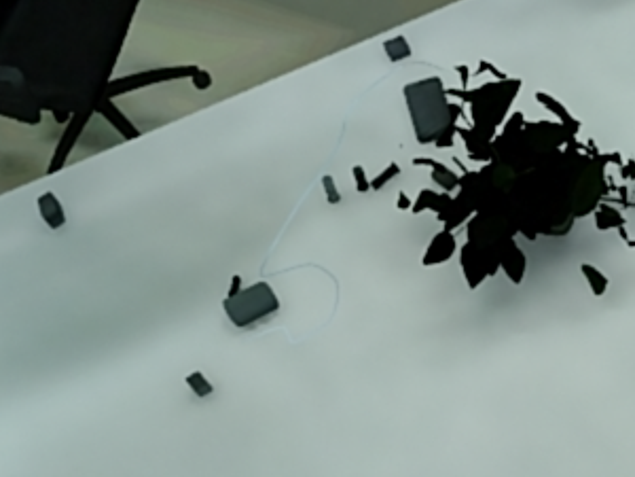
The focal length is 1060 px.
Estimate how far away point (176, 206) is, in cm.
218.7
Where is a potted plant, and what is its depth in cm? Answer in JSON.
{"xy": [561, 191], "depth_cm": 189.0}
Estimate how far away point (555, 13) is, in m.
2.315
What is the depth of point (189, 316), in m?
2.054
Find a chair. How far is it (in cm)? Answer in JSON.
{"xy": [28, 39], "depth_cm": 279.2}
